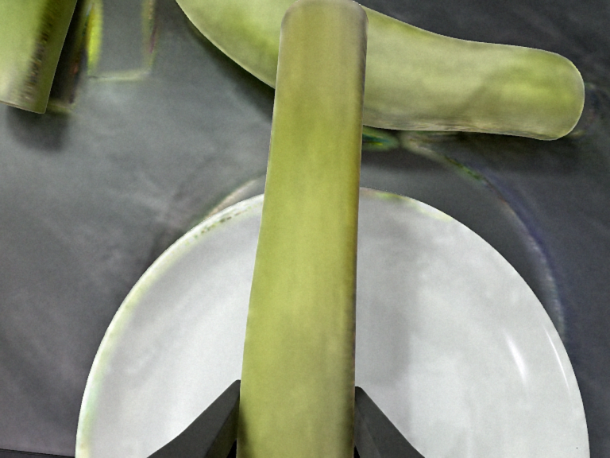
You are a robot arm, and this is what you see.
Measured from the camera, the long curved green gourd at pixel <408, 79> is 165 mm away.
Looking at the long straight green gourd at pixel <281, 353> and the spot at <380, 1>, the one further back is the spot at <380, 1>.
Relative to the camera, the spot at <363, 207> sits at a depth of 174 mm.
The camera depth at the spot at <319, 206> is 98 mm.
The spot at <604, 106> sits 213 mm from the camera.
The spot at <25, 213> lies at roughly 187 mm from the camera.
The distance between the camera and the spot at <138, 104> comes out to 202 mm.
